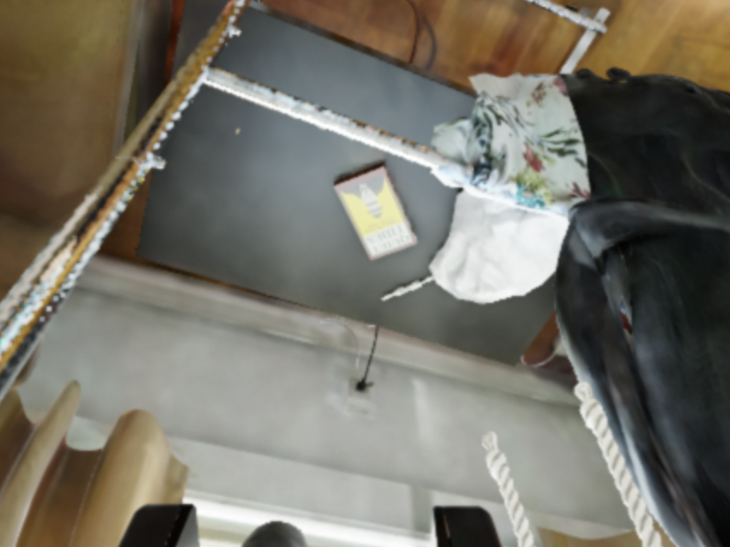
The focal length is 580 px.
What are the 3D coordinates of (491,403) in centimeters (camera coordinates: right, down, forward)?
(40.3, 41.4, 186.6)

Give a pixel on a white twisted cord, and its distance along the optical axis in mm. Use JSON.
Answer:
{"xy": [598, 422], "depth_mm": 416}

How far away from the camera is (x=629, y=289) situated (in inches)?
24.22

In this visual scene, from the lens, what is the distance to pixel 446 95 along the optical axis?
3.346 ft

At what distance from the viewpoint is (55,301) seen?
0.924ft

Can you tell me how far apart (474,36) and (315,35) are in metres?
0.589

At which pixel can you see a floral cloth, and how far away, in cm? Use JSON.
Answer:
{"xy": [522, 116], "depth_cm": 75.0}

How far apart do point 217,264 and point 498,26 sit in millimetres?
868

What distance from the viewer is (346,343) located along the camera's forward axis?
181.7 cm

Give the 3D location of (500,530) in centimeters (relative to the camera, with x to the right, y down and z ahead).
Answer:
(32.5, 61.9, 141.4)

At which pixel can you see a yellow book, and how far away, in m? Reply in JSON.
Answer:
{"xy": [383, 221], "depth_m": 1.148}

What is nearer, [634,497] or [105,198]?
[105,198]

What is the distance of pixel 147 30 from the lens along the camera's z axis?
3.756 feet

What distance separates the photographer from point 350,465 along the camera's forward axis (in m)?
1.491

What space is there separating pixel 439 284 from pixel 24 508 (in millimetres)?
839

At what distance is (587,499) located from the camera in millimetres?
1688

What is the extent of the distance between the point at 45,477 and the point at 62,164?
1.900ft

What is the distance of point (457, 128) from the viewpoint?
66.5 cm

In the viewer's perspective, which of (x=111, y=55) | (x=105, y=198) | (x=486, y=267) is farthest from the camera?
(x=486, y=267)

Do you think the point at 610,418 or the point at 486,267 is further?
the point at 486,267
